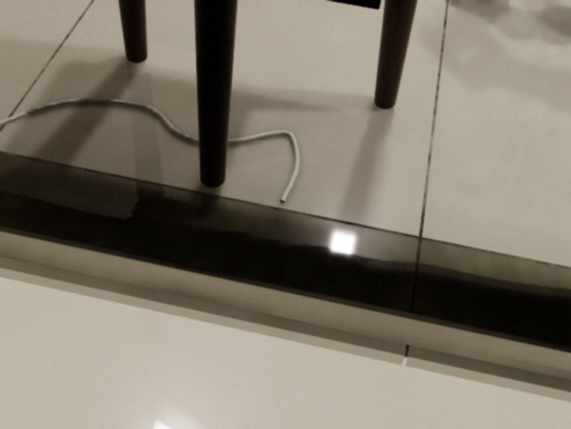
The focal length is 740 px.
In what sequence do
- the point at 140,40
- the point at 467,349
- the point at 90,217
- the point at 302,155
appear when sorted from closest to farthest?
the point at 467,349 < the point at 90,217 < the point at 302,155 < the point at 140,40

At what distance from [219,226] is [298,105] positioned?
0.271 metres

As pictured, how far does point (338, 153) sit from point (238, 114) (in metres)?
0.164

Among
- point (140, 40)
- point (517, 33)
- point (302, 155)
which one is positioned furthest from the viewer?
point (517, 33)

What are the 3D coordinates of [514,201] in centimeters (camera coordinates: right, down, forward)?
(31.7, -1.8, 102.9)

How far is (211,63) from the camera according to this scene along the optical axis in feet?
2.813

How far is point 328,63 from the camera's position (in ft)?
3.974

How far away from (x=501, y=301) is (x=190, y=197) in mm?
420

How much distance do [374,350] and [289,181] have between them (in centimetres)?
27.4

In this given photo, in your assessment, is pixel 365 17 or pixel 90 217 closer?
pixel 90 217

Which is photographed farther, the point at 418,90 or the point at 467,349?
the point at 418,90

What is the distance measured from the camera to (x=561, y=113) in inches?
45.87

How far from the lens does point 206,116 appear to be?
3.005 ft

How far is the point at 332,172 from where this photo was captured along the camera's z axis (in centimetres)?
104.2

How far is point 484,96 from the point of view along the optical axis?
1.180 metres

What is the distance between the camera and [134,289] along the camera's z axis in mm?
887

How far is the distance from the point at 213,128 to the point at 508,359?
1.459 ft

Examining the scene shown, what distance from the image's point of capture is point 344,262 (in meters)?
0.937

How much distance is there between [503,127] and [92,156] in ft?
2.006

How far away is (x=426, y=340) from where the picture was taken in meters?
0.847

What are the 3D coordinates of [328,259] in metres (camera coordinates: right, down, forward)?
(0.055, 0.057, 0.938)

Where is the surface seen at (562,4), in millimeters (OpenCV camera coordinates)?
(515, -391, 1382)

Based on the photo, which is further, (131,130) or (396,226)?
(131,130)
